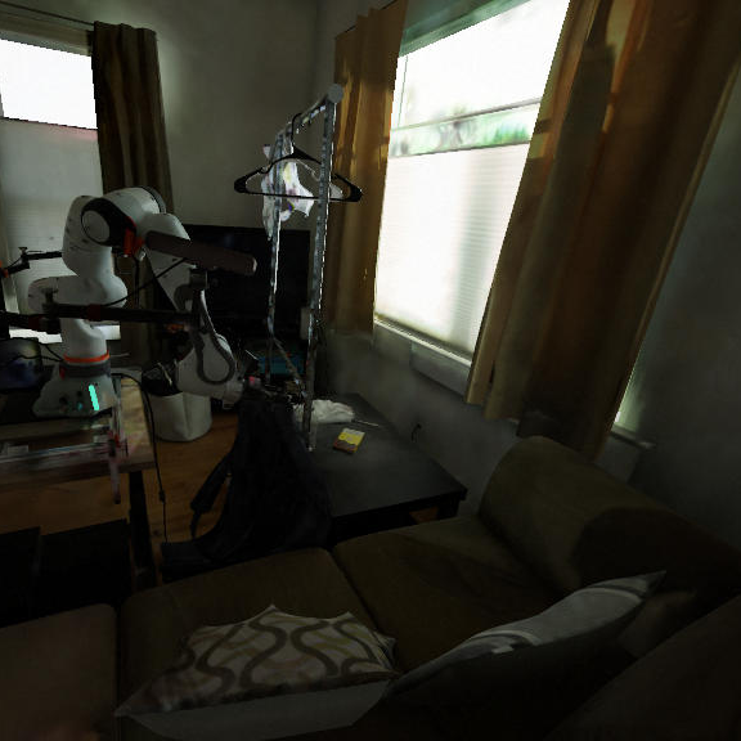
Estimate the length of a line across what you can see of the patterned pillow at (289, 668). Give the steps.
Physical span ≈ 46.5 cm
Edge pixels: (132, 695), (392, 651)
Span in pixels = √((392 − 132)² + (695 − 651)²) = 264 px
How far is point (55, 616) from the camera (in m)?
1.01
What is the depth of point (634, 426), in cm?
139.2
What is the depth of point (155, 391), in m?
2.46
